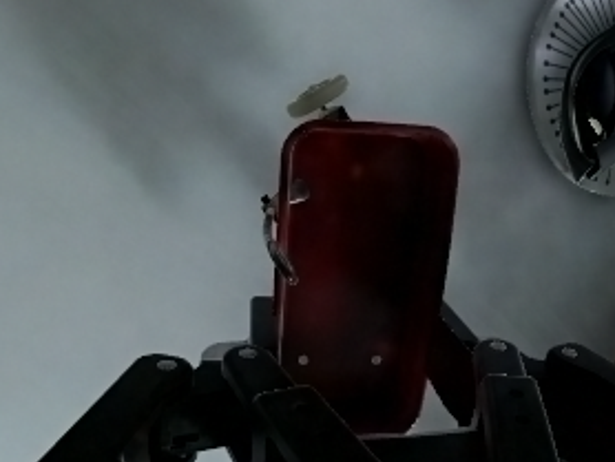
How far is the spot at (195, 184) from the red toy wagon at (379, 308), in centimetres? Answer: Approx. 8.4 cm
How far is the spot at (255, 253) from the spot at (390, 359), in centimetres? Answer: Approx. 6.9 cm
How far is the spot at (532, 452) from the spot at (507, 303), in centimetres? Answer: Approx. 16.5 cm
How far is the spot at (346, 138) from the spot at (273, 182), in centimetres? Answer: Approx. 5.7 cm
What distance is the red toy wagon at (379, 308) from the camera at, in centimetres? Answer: Approx. 17.1 cm
Pick the farther one: the spot at (507, 303) or the spot at (390, 359). Answer: The spot at (507, 303)
